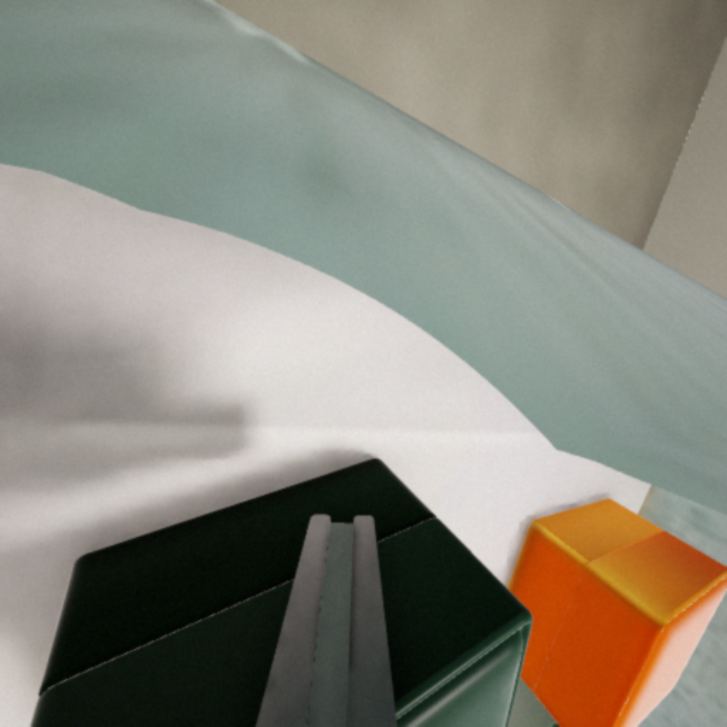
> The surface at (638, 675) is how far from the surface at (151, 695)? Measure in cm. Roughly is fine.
Straight line: 23 centimeters.
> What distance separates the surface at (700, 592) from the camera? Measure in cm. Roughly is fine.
Around 19 centimeters.
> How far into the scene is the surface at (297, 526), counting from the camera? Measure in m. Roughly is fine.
0.11 meters.
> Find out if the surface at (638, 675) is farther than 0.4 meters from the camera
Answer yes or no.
no
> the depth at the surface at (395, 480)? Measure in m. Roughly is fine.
Estimated at 0.13 meters.
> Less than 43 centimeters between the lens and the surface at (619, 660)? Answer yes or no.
yes
